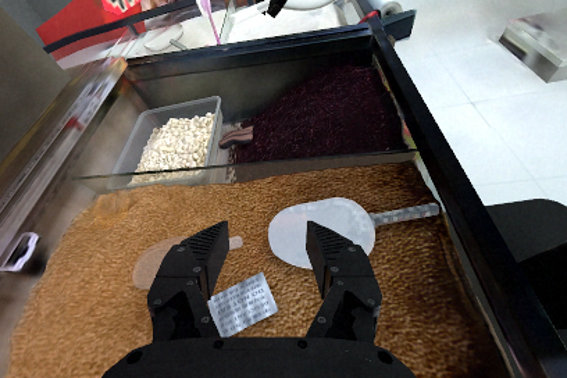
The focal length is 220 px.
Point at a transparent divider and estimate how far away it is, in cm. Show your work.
Position in the image: (206, 178)
Edges: (84, 186), (413, 158)
Span in the image = sqrt((413 - 84)^2 + (186 - 158)^2) = 330 px
Real span: about 73.2 cm
Depth = focal length * real span / span in the image = 220 * 73.2 / 330 = 48.8 cm
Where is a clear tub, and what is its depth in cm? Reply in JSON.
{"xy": [157, 120], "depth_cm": 75.4}
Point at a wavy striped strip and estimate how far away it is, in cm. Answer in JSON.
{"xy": [246, 135], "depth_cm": 71.0}
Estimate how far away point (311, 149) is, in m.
0.558
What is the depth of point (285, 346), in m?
0.064
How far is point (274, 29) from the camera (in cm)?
94.0
